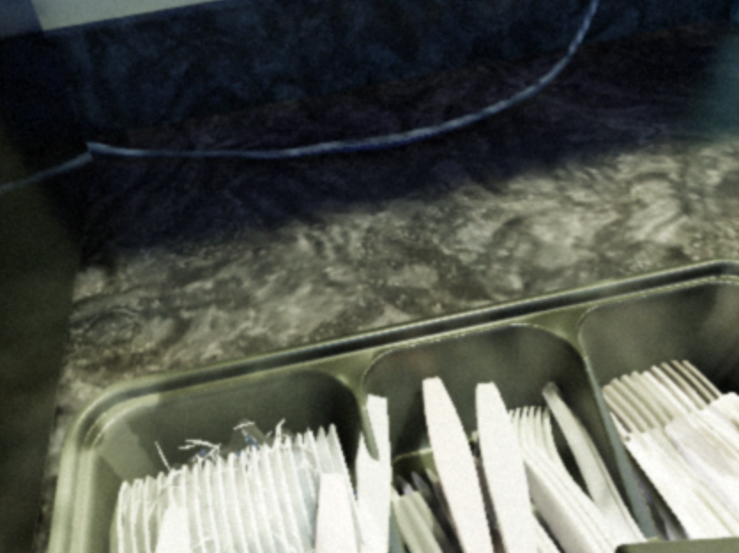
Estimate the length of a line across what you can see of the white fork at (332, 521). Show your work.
Actual size ≈ 1.2 cm
Edge pixels: (316, 521), (351, 521)
Apparent size = 351 - 316 = 35 px
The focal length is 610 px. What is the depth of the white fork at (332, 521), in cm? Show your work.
Distance = focal length · actual size / apparent size = 610 · 1.2 / 35 = 20.9 cm
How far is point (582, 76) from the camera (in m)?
0.55
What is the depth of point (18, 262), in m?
0.30
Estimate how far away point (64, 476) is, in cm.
21.6
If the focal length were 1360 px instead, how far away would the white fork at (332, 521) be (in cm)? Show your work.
Distance = focal length · actual size / apparent size = 1360 · 1.2 / 35 = 46.6 cm
